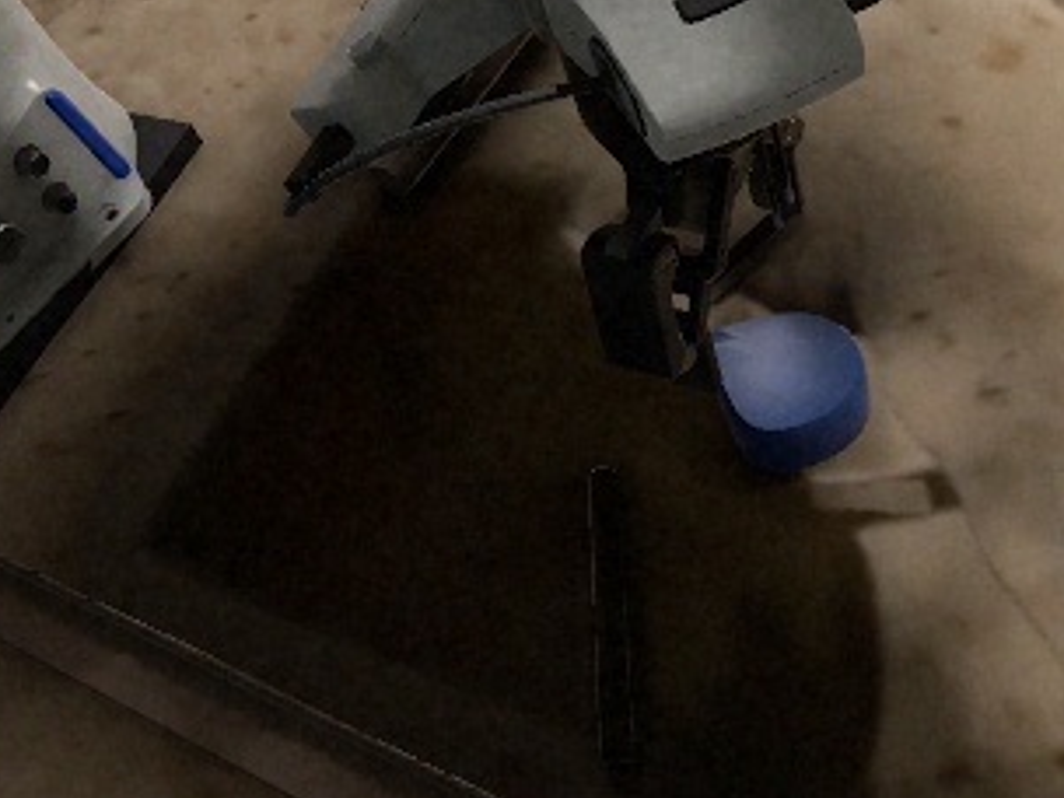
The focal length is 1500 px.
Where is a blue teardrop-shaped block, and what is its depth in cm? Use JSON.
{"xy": [806, 376], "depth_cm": 60.1}
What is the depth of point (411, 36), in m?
0.482
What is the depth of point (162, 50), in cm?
94.4
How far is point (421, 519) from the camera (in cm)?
64.8
